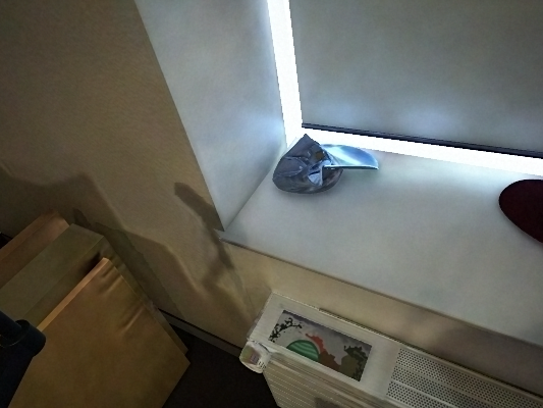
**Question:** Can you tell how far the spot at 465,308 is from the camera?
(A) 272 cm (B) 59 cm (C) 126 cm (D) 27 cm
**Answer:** B

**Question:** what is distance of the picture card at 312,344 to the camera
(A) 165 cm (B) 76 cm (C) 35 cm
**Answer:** B

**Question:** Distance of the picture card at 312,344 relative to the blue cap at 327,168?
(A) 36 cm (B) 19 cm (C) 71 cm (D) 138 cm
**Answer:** A

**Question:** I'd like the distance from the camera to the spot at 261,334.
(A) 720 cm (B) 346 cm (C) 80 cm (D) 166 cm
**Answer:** C

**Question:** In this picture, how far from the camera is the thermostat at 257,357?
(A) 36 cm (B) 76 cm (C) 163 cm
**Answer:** B

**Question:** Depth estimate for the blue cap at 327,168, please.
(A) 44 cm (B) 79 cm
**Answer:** B

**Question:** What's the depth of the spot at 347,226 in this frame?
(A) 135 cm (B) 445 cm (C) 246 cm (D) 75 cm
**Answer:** D

